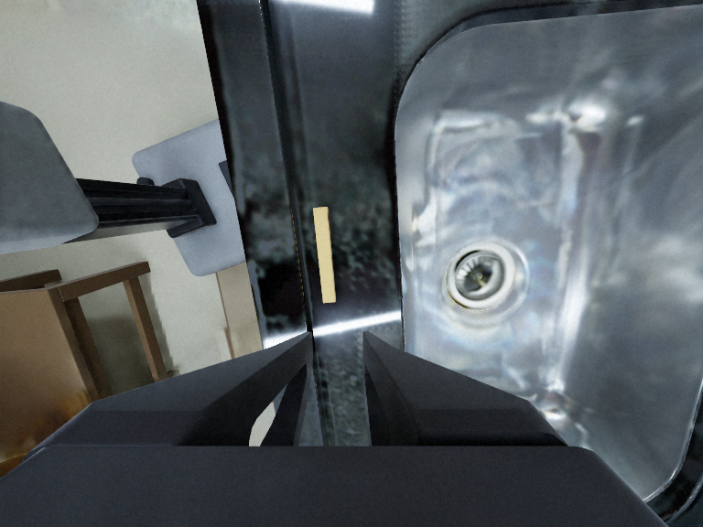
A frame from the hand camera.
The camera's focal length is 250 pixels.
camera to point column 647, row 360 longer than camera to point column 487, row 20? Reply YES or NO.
YES
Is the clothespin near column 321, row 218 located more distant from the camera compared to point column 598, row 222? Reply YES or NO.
NO
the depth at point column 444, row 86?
28.6 cm
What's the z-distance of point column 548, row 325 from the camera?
40.7 cm
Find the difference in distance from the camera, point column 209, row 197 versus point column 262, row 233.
67.0 cm
